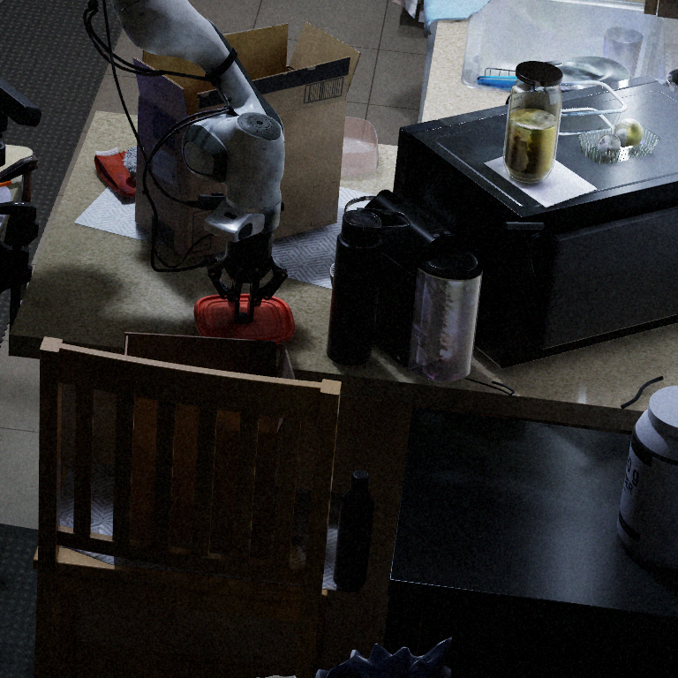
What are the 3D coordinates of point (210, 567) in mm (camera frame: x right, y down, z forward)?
(-197, 349, 4222)

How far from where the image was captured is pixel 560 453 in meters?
4.292

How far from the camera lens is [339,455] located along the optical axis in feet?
15.566

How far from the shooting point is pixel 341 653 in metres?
4.954

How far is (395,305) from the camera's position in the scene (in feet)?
14.463

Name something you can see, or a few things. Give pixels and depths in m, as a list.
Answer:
- clear jar (522, 161): 4.347 m
- cylindrical container (442, 298): 4.329 m
- black cylindrical canister (356, 294): 4.356 m
- chair (176, 388): 4.024 m

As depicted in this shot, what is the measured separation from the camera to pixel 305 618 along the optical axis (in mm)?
4250

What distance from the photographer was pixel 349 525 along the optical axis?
421.1 cm

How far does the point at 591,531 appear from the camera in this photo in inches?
161.93

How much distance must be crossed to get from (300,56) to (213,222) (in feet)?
1.860

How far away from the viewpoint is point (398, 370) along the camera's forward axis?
4.428 meters

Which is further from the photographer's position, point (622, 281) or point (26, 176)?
point (26, 176)

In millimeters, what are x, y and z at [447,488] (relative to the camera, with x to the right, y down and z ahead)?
(164, 227, 4179)

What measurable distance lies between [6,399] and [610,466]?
6.328 feet

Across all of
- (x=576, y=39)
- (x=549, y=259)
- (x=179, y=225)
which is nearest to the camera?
(x=549, y=259)

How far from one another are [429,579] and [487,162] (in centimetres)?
78.4

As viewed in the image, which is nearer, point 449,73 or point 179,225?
point 179,225

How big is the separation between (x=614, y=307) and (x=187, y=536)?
0.785m
